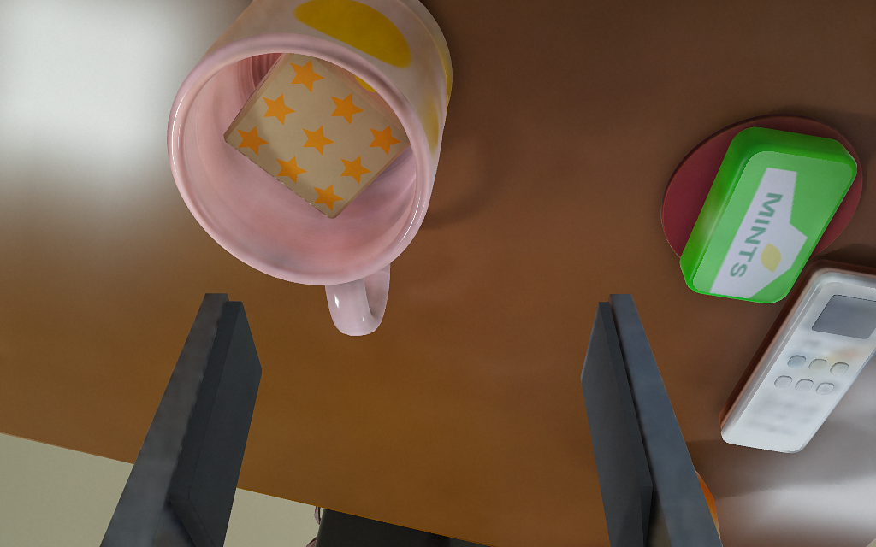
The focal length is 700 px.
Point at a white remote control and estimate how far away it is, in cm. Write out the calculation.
Position in the image: (821, 362)
Opposite edges: (766, 334), (851, 385)
Size in the image = sqrt((851 - 766)^2 + (385 - 334)^2) = 99 px
True size: about 5.4 cm
Distance = focal length * true size / size in the image = 700 * 5.4 / 99 = 38.2 cm
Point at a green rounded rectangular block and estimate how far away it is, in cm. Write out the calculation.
Position in the image: (731, 236)
Opposite edges: (732, 298), (804, 134)
Size in the image = sqrt((804 - 732)^2 + (298 - 134)^2) = 179 px
True size: about 8.6 cm
Distance = focal length * true size / size in the image = 700 * 8.6 / 179 = 33.6 cm
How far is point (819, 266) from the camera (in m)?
0.35
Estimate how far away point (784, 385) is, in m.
0.39
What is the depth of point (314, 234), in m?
0.29
